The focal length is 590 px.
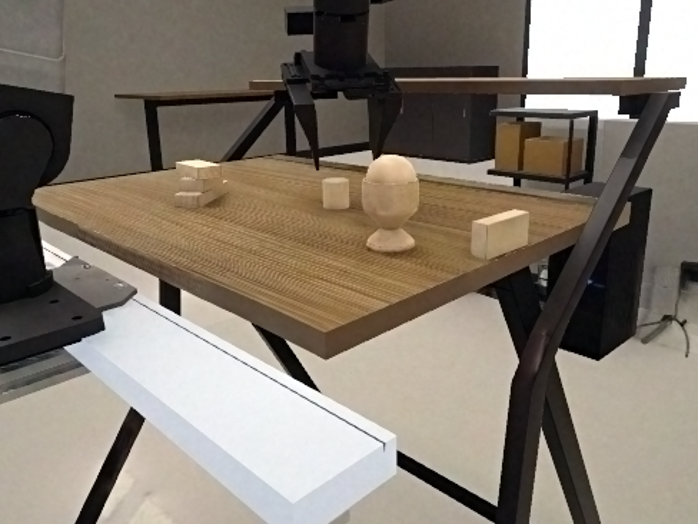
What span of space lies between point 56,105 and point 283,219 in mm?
259

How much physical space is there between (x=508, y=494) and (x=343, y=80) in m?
0.421

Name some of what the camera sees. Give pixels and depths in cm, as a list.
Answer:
- wooden block (514,235): 48.3 cm
- wooden egg cup (401,198): 46.9 cm

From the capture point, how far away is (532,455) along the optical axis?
53.9 centimetres

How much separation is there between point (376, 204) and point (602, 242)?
0.780 feet

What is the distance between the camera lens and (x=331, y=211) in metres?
0.636

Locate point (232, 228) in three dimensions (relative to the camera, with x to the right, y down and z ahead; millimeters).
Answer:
(-114, -33, 574)

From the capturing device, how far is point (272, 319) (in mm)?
383

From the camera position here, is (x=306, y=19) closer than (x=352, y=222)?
No

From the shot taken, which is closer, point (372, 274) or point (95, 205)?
point (372, 274)

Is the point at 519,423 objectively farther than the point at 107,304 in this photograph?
Yes

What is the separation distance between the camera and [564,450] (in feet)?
2.139

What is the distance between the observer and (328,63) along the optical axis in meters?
0.586

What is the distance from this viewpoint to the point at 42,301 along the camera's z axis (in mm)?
398

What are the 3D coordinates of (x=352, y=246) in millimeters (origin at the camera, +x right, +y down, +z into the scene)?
(3, -13, 506)

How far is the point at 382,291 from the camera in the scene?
404mm

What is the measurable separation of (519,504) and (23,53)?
531mm

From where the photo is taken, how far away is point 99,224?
601mm
